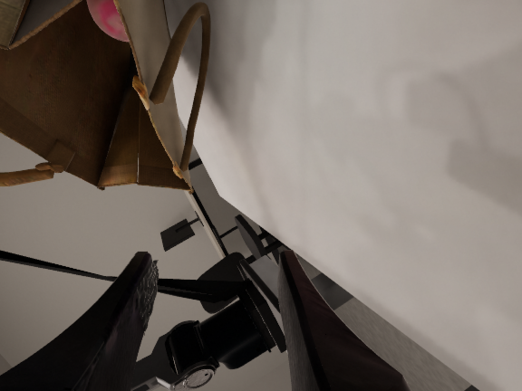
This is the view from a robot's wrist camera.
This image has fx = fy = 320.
In this wrist-cam shot, is the brown bag at <4, 78> on the left or the right side of the fingers?

Left

How far apart are the jaw tips and the spot at pixel <143, 108> in centimetres?

About 36.1 centimetres

Tool tip moves 40 centimetres along its heading. Still short of the brown bag at <4, 78> afterwards?

No

